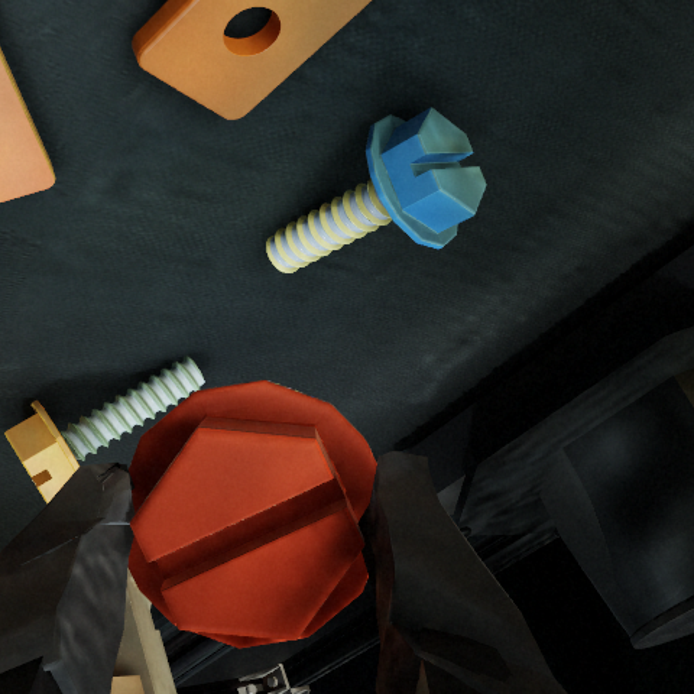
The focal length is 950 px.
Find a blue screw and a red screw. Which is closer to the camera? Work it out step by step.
Blue screw: pixel (435, 185), depth ≈ 21.0 cm
Red screw: pixel (207, 498), depth ≈ 10.8 cm
Comparison: 10.8 < 21.0
Answer: red screw
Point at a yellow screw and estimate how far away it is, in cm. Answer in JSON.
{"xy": [42, 454], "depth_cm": 26.4}
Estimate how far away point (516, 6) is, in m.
0.214
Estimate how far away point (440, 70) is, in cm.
22.3
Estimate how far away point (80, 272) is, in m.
0.240
